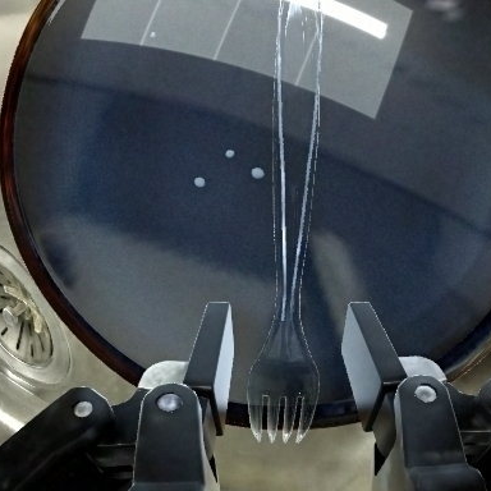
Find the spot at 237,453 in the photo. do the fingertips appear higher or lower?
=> In the photo, the fingertips appear higher than the spot at 237,453.
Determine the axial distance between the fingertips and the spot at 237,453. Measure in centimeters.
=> 2.3cm.
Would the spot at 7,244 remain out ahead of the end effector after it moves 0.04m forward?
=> no
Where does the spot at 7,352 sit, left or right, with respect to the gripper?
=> Pretty sure it's left.
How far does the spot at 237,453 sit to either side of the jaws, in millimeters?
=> 29mm to the left or so.
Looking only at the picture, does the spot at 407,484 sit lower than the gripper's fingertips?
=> Yes.
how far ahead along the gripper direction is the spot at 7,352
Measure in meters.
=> Roughly 0.032m.
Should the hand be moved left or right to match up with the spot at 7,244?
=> My answer: left.
